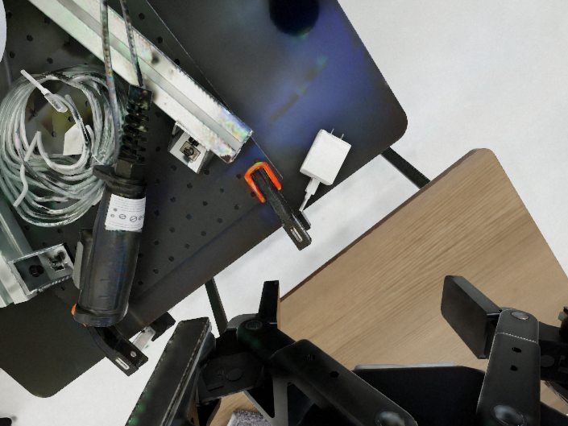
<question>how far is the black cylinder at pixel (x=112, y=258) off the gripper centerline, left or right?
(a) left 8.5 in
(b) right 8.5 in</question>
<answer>(a)</answer>
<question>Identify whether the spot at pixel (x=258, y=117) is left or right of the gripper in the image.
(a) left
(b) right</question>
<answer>(a)</answer>
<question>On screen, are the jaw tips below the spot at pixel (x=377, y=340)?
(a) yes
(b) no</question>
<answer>(b)</answer>
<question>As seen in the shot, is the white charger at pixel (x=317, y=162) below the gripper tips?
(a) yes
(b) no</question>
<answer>(b)</answer>
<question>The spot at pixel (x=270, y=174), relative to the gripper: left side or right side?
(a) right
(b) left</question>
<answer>(b)</answer>
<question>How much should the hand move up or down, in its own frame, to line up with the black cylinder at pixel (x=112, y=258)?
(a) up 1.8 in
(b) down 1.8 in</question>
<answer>(b)</answer>
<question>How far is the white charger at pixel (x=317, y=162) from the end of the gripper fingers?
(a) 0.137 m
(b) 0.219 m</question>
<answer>(b)</answer>
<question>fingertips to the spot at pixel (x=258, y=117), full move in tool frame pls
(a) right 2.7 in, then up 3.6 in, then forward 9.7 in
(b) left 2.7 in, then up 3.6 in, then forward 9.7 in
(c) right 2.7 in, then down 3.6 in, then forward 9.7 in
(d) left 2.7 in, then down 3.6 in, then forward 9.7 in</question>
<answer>(b)</answer>
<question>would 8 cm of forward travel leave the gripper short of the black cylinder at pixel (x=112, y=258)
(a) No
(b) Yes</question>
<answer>(b)</answer>
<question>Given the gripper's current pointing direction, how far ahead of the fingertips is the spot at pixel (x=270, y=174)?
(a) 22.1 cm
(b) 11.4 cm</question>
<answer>(a)</answer>
